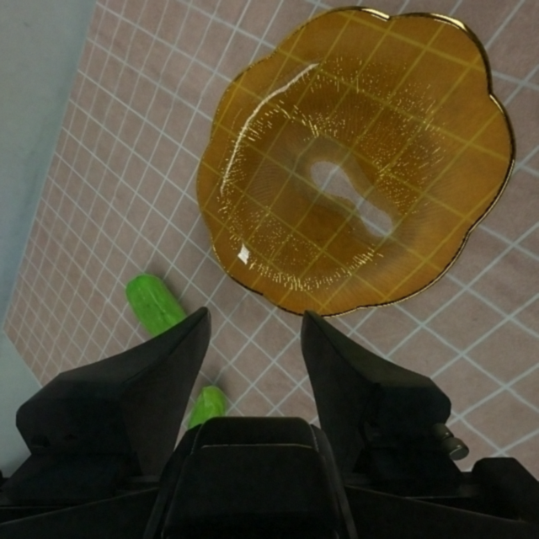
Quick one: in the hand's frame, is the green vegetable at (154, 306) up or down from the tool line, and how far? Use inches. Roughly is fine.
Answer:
Go 2 in down.
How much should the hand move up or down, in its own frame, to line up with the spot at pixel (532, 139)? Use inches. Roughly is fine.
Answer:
The TCP, moving up or down in the gripper's frame to center on the spot at pixel (532, 139), needs to go 5 in up.
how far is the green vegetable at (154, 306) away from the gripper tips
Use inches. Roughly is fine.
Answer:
That's about 7 in.
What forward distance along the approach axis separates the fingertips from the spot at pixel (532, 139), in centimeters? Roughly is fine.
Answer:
5 cm more.
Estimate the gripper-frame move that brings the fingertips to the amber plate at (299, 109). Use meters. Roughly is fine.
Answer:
Move the gripper 0.04 m to the right, 0.17 m up and 0.13 m forward.
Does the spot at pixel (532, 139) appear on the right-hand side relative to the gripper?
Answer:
yes
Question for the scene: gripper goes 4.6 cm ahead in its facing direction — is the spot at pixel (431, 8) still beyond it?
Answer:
yes
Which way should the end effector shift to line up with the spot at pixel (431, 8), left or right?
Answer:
From what I can see, right.
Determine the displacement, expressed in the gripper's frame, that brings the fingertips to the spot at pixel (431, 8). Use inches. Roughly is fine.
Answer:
In the end effector's own frame, reaching the spot at pixel (431, 8) takes a move of 6 in to the right, 9 in up and 4 in forward.
